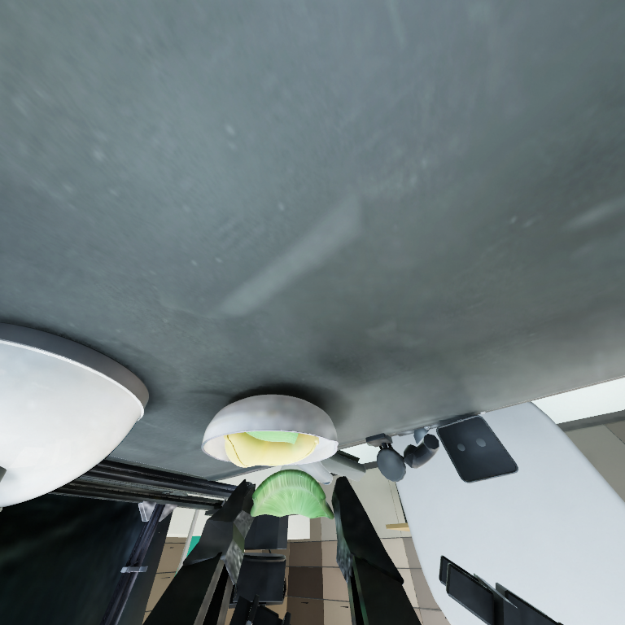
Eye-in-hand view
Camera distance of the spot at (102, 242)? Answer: 8.7 centimeters
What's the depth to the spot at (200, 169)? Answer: 7.1 centimeters
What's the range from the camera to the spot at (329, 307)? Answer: 11.3 centimeters
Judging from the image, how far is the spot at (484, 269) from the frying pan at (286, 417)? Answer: 14.9 centimeters
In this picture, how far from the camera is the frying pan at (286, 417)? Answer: 14.2 centimeters
